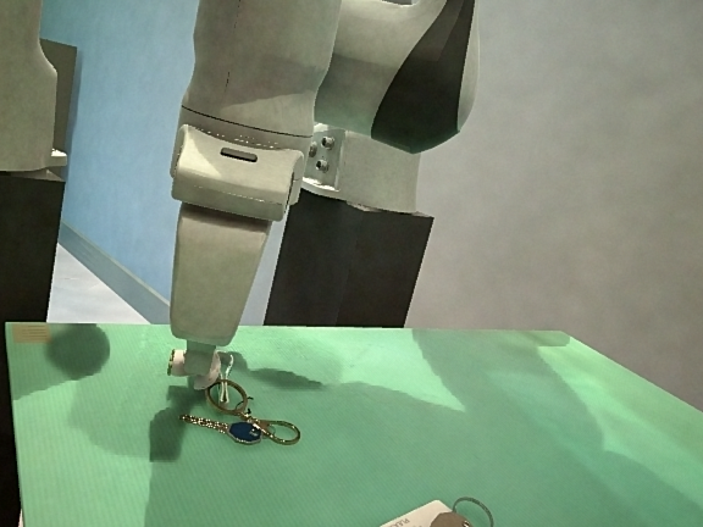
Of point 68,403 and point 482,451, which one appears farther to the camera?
point 482,451

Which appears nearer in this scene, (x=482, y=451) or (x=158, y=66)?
(x=482, y=451)

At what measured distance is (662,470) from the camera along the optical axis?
1.747ft

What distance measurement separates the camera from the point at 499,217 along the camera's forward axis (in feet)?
3.97

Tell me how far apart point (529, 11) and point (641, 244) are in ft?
1.56

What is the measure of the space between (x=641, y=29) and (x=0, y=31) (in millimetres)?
950

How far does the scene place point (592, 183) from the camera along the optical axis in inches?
42.72

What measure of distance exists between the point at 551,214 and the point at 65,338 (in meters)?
0.89

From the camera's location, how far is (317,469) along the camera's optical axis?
1.335ft

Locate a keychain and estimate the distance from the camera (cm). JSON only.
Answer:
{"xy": [241, 427], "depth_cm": 42.2}

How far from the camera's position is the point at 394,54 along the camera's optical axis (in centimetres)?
41.9

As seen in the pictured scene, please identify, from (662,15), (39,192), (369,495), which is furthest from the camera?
(662,15)

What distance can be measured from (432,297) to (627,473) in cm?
81.5

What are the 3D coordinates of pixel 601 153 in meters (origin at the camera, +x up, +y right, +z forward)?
(0.186, 0.419, 1.075)

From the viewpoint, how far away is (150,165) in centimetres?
218.7

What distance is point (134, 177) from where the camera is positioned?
7.452 ft

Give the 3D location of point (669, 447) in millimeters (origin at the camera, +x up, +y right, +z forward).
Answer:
(-166, 287, 580)

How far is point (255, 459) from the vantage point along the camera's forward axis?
1.310 feet
